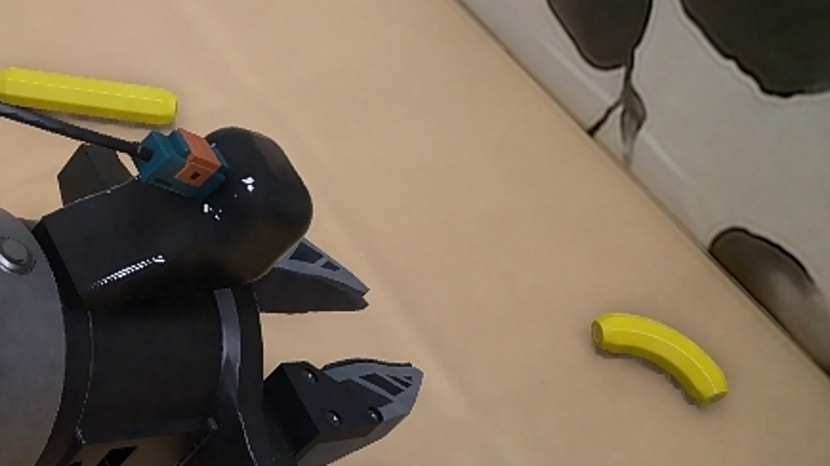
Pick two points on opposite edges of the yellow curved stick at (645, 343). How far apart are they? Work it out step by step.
True span ≈ 6.5 cm
Edges: (598, 317), (726, 388)
Span in pixels = √((726 - 598)² + (388 - 317)²) = 146 px
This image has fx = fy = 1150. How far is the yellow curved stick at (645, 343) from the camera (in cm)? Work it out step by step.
Distance = focal length · true span / span in pixels = 1150 · 6.5 / 146 = 51.2 cm
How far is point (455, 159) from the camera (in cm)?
59.0
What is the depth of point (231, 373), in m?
0.314
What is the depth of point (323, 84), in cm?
60.1
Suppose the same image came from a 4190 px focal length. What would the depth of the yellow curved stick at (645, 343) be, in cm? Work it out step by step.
Distance = focal length · true span / span in pixels = 4190 · 6.5 / 146 = 186.5 cm
